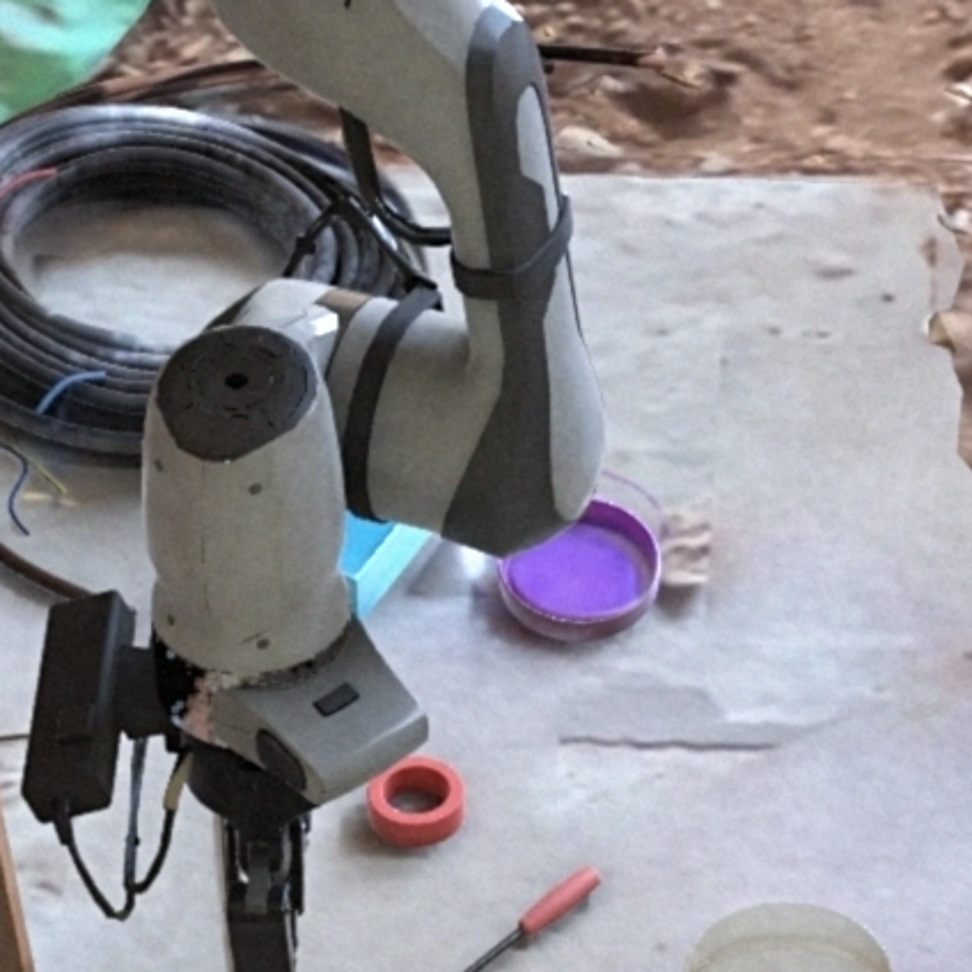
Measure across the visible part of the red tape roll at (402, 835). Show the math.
Real size: about 4.9 cm
Opposite edges: (367, 802), (464, 802)
Apparent size = 464 - 367 = 97 px
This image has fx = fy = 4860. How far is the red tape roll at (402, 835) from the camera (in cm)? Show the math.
Distance = focal length * real size / apparent size = 4860 * 4.9 / 97 = 245.5 cm
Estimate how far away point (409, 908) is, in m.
2.41
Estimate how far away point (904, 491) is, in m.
2.63
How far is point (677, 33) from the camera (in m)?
2.95
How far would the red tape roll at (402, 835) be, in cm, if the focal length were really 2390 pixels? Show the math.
Distance = focal length * real size / apparent size = 2390 * 4.9 / 97 = 120.7 cm
